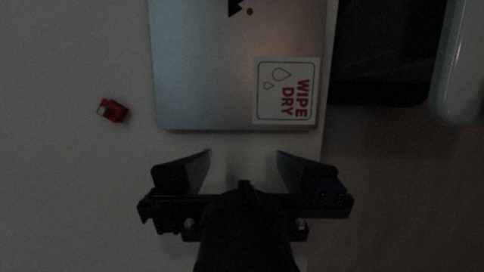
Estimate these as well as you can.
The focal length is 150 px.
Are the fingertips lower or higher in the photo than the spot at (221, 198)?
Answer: higher
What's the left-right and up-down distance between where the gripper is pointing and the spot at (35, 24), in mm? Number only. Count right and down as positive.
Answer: -289, -162
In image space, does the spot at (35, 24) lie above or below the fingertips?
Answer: above
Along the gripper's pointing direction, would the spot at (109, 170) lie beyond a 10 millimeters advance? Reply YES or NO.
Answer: YES
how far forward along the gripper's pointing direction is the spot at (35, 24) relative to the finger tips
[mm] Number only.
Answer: 75
